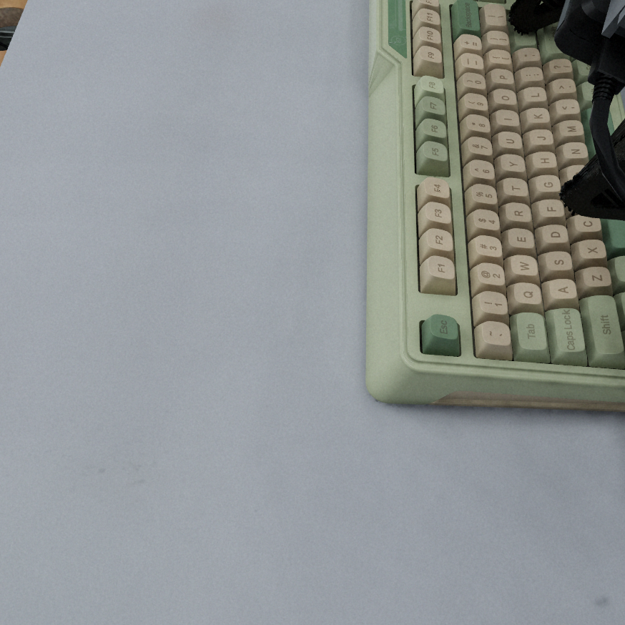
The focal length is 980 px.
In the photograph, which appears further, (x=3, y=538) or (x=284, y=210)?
(x=284, y=210)

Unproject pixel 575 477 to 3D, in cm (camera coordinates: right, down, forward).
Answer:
(12.8, 8.0, 47.8)

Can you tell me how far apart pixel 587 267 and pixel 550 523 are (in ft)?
0.466

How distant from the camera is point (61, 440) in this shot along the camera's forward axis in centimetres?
49.0

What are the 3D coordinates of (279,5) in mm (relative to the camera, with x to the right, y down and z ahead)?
(-24, -219, 701)

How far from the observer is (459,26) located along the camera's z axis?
2.066ft

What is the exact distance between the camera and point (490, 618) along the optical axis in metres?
0.436

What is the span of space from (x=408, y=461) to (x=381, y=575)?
6.0 centimetres

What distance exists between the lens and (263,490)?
0.473m

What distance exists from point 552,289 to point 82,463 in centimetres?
25.3

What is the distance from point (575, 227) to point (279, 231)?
16.7cm

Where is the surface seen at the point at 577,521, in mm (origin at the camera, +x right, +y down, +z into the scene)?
(125, 99, 464)

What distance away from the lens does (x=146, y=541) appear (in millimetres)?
457

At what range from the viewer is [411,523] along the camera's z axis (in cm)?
46.3

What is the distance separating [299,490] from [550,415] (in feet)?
0.440

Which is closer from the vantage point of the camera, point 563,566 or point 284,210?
point 563,566

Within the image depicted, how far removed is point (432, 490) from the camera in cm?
47.4

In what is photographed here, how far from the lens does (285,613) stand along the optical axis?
1.433 ft

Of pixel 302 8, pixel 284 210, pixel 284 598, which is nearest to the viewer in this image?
pixel 284 598

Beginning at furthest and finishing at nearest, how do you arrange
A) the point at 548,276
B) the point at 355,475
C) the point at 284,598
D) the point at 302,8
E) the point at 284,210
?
the point at 302,8, the point at 284,210, the point at 548,276, the point at 355,475, the point at 284,598

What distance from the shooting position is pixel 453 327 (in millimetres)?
484

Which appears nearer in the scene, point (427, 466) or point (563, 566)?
point (563, 566)

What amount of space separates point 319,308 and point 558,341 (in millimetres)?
130
